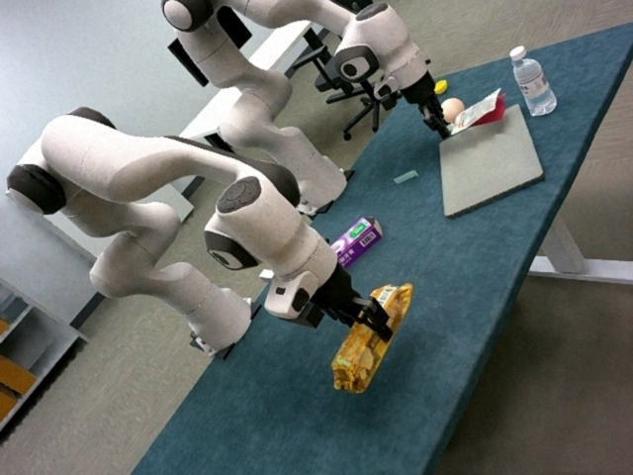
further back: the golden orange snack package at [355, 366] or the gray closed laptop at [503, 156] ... the gray closed laptop
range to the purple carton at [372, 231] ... 120.3 cm
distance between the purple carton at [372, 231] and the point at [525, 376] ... 77.8 cm
